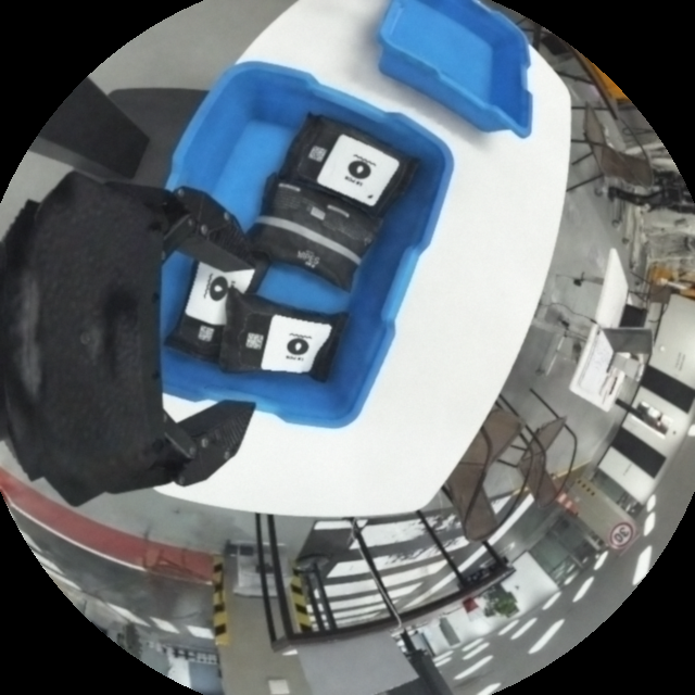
Operator: Which one is less deep in the scene, the chair located at (476, 520) or the blue bin located at (444, 77)? Answer in JSON.
Robot: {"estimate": "blue bin"}
Operator: How far is the point at (174, 166) from where the picture was taken, in mm? Answer in JSON.
Robot: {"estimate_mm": 140}
Operator: Can you see whether the black package located at (253, 331) or the point at (415, 407) is farther from the camera? Answer in JSON.
Robot: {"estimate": "point at (415, 407)"}
Operator: how far away is the point at (426, 292) from the camera in this shot
(Unit: mm) Answer in JSON.
Robot: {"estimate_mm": 324}
